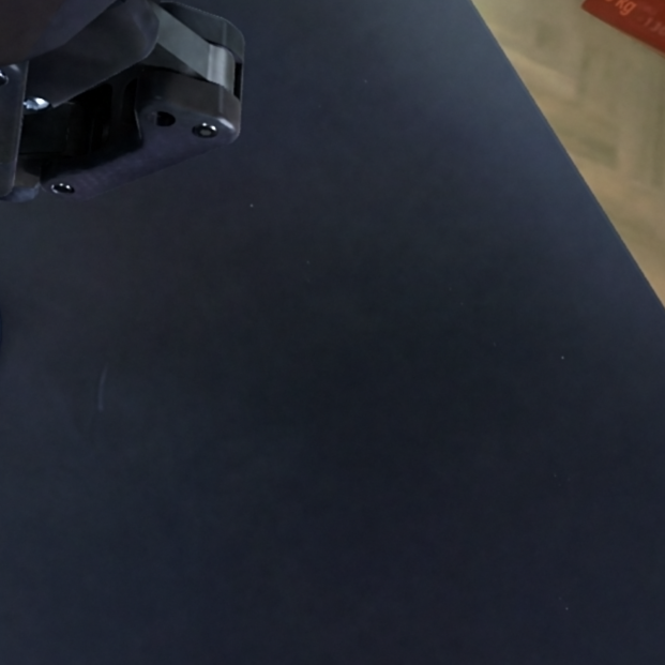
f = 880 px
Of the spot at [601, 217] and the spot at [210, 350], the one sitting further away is the spot at [601, 217].
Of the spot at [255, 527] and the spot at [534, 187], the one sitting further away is the spot at [534, 187].
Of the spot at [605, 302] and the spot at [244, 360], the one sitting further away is the spot at [605, 302].
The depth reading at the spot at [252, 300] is 16.6 in.
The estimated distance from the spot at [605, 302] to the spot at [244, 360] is 8.0 in.
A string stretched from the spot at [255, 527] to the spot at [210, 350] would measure 3.2 in.
